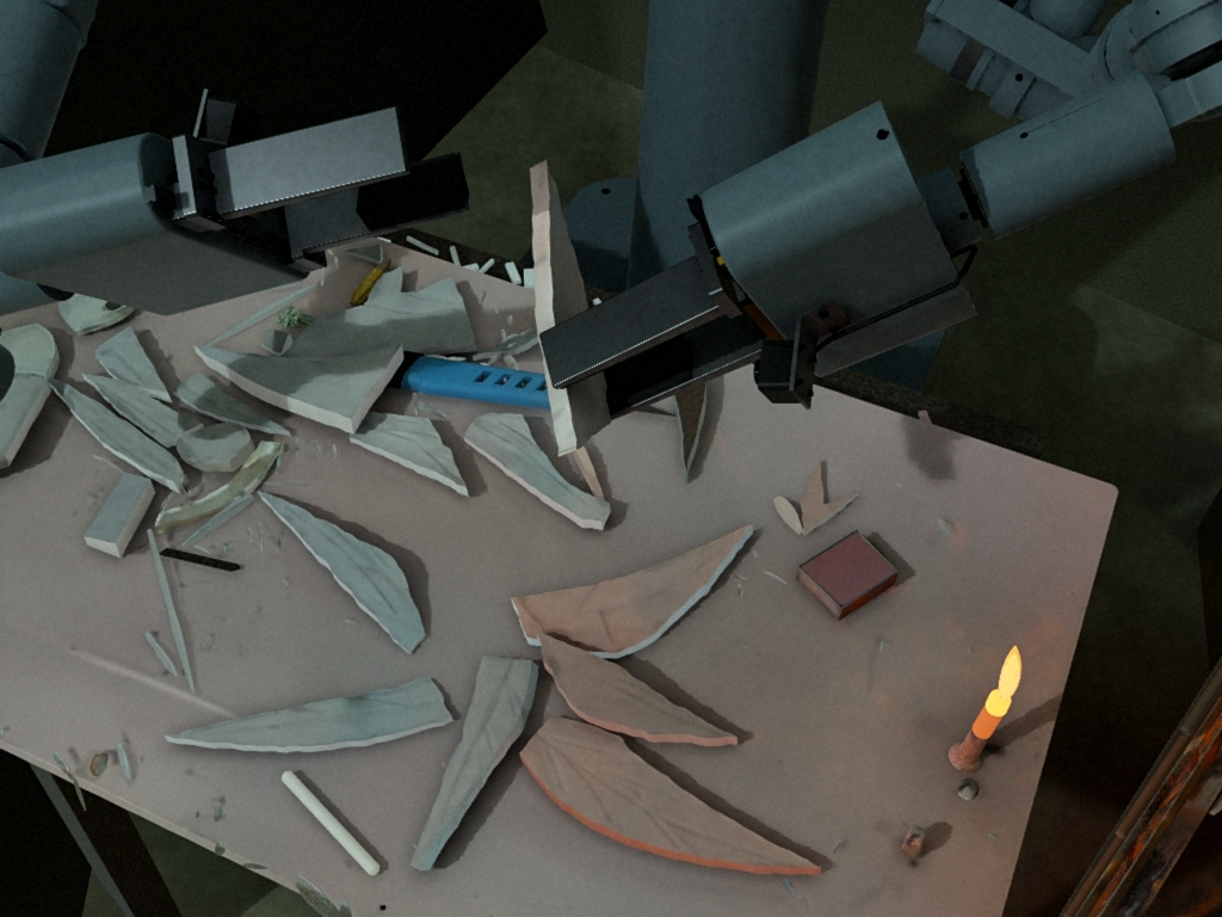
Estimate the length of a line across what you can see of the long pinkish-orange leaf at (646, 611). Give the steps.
Physical size ≈ 4.5 cm
Endpoints: (634, 572), (655, 639)
Size in the image = √((655 − 634)² + (639 − 572)²) = 70 px
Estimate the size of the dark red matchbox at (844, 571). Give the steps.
Physical size ≈ 4.3 cm
Endpoints: (828, 546), (865, 604)
Size in the image = √((865 − 828)² + (604 − 546)²) = 69 px
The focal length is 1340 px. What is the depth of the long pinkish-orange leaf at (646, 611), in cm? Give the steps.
Distance from the camera = focal length × physical size / size in the image = 1340 × 4.5 / 70 = 86.1 cm
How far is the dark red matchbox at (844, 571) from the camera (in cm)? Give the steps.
Distance from the camera = focal length × physical size / size in the image = 1340 × 4.3 / 69 = 83.5 cm
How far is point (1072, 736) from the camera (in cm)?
160.9
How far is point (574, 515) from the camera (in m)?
0.860
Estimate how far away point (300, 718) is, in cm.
75.6
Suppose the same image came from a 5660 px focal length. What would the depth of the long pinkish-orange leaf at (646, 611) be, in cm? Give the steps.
Distance from the camera = focal length × physical size / size in the image = 5660 × 4.5 / 70 = 363.9 cm
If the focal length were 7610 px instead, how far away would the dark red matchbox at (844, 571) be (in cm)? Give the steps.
Distance from the camera = focal length × physical size / size in the image = 7610 × 4.3 / 69 = 474.2 cm
